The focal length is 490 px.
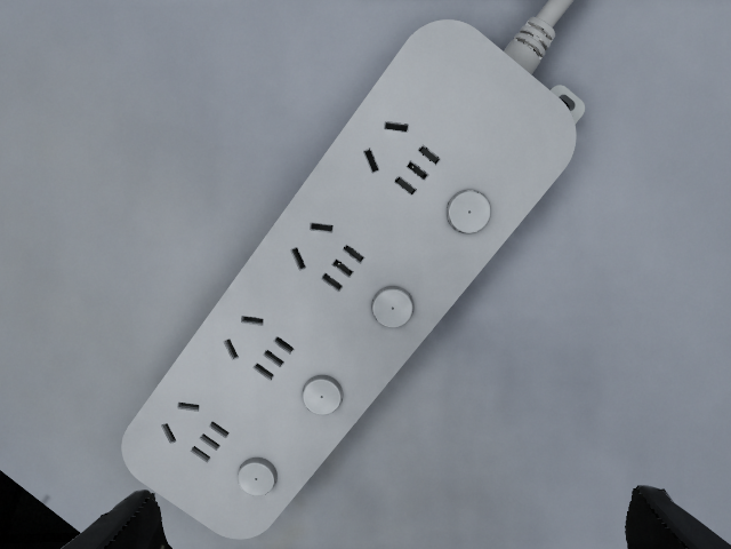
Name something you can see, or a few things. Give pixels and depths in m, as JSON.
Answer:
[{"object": "white power cord", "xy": [551, 8], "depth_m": 0.159}, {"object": "white power strip", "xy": [227, 406], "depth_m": 0.182}]

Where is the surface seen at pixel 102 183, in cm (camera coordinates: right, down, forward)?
(-10.7, -3.7, 20.2)

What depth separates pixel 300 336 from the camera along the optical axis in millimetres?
175

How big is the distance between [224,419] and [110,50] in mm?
148

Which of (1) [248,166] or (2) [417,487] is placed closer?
(1) [248,166]

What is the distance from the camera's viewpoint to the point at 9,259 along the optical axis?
0.210 meters

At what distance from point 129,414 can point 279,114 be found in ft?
0.480

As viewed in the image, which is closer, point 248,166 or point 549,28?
point 549,28

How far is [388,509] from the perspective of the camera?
22.0 cm

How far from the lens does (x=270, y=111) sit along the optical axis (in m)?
0.192

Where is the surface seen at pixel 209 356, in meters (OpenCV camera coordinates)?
(-0.057, 0.030, 0.179)

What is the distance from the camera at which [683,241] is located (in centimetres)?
19.0

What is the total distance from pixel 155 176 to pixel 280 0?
0.084 meters

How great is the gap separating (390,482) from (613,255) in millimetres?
136

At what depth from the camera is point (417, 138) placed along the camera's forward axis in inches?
6.32

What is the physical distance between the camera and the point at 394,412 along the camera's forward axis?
0.211 metres

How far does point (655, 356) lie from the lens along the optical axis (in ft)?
0.653

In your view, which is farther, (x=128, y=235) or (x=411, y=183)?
(x=128, y=235)
